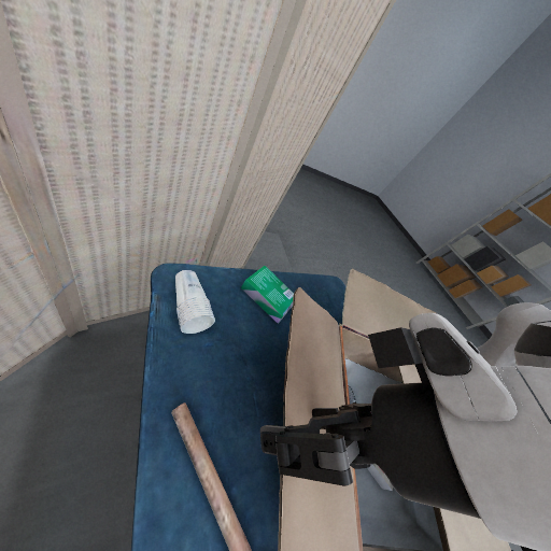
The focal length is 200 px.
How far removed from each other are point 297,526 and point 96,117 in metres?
0.675

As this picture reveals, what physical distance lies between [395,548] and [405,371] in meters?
0.290

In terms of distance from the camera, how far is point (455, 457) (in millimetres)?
116

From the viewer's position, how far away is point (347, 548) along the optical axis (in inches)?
8.89

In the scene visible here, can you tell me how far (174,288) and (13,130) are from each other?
14.72 inches

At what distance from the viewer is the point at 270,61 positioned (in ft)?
1.541

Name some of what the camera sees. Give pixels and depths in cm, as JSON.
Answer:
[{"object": "wooden rolling pin", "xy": [211, 480], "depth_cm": 32.9}, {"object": "green box", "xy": [267, 287], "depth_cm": 59.5}]

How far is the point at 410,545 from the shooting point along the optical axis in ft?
1.199

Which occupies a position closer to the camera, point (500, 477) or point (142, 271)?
point (500, 477)

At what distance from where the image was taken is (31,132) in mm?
353

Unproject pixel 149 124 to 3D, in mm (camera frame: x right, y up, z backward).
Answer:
(-272, 325, -439)

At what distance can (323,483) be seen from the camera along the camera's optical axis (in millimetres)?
239

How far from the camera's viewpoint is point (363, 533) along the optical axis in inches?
13.70

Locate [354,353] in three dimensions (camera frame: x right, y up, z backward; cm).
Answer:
(20.8, -20.5, -53.6)

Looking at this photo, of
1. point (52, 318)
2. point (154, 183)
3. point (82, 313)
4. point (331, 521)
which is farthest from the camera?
point (82, 313)

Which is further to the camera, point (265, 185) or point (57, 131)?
point (265, 185)

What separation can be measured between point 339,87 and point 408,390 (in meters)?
1.027

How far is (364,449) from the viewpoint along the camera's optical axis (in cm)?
15.4
